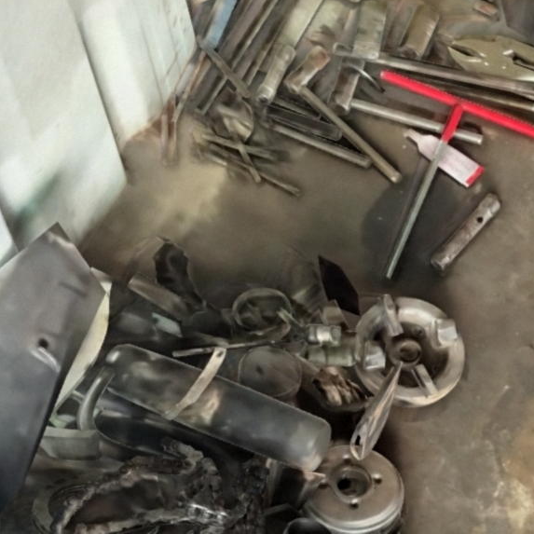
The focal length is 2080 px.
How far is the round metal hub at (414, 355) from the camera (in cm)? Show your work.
Physical size ≈ 11.7 cm
Edges: (357, 325), (459, 379)
Apparent size = √((459 - 357)² + (379 - 325)²) = 115 px
Depth = focal length × physical size / apparent size = 2080 × 11.7 / 115 = 211.6 cm
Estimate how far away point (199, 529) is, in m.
1.959
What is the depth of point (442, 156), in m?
2.280
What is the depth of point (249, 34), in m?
2.408
